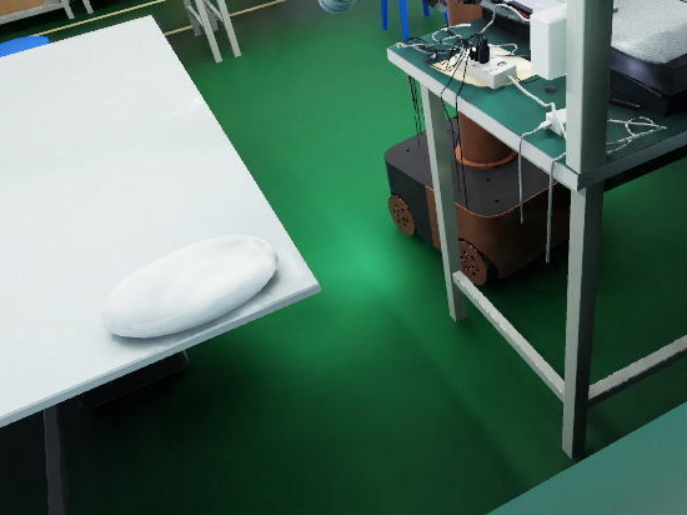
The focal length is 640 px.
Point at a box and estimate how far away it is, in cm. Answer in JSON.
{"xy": [553, 33], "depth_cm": 81.3}
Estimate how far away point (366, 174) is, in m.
2.439
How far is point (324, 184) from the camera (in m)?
2.427
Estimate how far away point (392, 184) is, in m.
2.007
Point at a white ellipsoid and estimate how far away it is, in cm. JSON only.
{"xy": [197, 278], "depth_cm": 78.7}
